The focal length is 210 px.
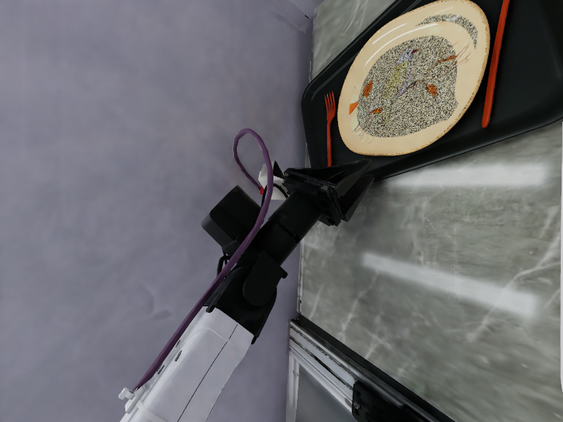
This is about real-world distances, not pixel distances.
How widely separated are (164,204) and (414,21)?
45.3cm

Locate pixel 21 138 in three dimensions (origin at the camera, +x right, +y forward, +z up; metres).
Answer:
(-0.289, 0.232, 0.080)

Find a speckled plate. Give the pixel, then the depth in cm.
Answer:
[449,54], 26.8 cm

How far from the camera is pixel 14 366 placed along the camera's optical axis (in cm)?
24.2

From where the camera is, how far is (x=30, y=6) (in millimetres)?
228

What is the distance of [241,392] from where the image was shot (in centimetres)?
46.2

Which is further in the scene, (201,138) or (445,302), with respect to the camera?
(201,138)

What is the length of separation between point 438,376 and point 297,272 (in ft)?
1.056

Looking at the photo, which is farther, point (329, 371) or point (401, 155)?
point (329, 371)

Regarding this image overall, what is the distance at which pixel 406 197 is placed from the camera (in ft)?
1.057

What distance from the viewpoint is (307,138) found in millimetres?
460

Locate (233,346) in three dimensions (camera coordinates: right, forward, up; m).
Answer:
(-0.045, 0.193, -0.126)

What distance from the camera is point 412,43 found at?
30.1 centimetres

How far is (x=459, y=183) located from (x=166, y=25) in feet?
1.551

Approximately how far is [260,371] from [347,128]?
57.1cm

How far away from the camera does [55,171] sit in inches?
9.85

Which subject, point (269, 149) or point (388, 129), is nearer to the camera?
point (388, 129)

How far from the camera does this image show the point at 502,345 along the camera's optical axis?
0.804 ft
